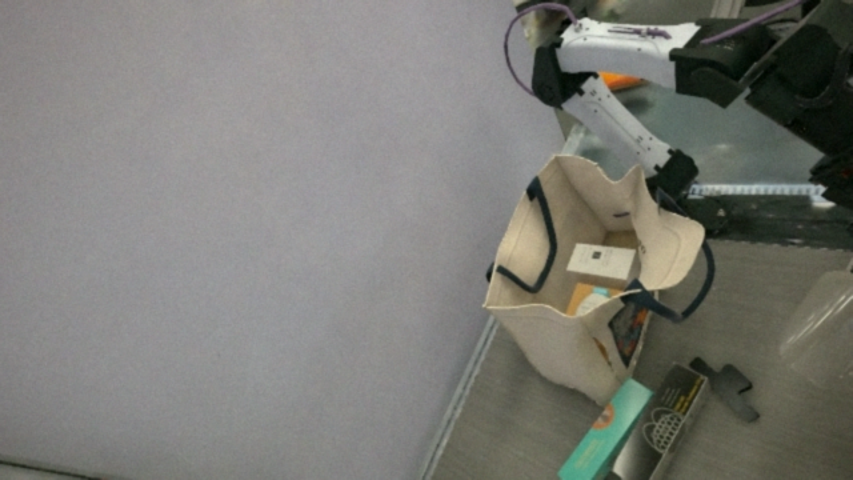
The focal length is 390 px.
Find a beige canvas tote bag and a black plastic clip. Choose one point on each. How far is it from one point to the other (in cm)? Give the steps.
Beige canvas tote bag: at (540, 240), depth ≈ 70.9 cm
Black plastic clip: at (727, 386), depth ≈ 56.3 cm
Difference across the image ≈ 31.1 cm
Depth difference = 70.9 - 56.3 = 14.6 cm
Total distance = sqrt(difference across the image^2 + depth difference^2) = sqrt(31.1^2 + 14.6^2) = 34.4 cm
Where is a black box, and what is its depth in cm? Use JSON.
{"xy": [677, 390], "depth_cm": 56.3}
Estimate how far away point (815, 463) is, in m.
0.482
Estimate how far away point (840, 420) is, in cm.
49.1
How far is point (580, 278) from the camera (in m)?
0.685
